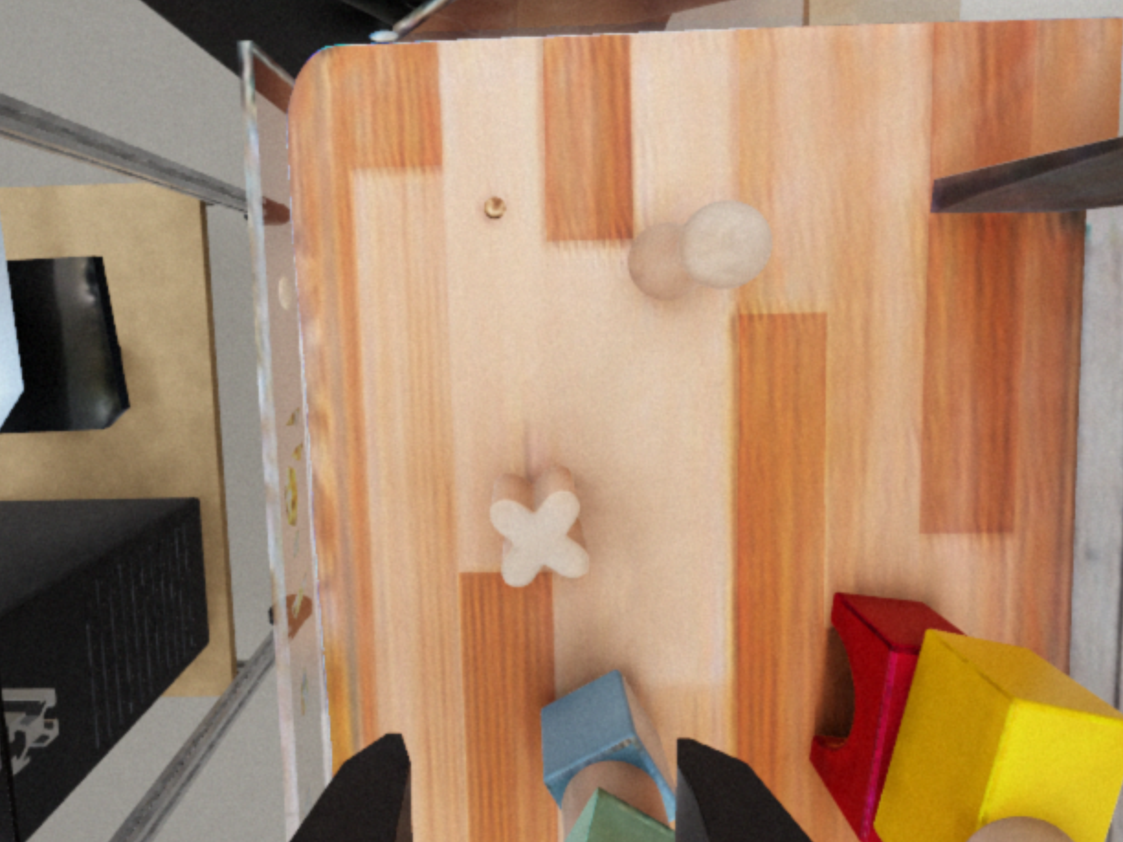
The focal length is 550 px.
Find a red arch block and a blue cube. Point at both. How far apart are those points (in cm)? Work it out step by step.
Red arch block: pixel (857, 758), depth ≈ 16.0 cm
Blue cube: pixel (588, 738), depth ≈ 16.3 cm
Difference across the image ≈ 7.9 cm
Depth difference = 16.3 − 16.0 = 0.3 cm
Straight-line distance = √(difference across the image² + depth difference²) = √(7.9² + 0.3²) = 7.9 cm
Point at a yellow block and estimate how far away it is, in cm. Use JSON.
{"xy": [1041, 753], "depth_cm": 12.2}
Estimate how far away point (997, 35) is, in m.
0.167
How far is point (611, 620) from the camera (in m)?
0.183
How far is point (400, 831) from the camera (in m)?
0.078
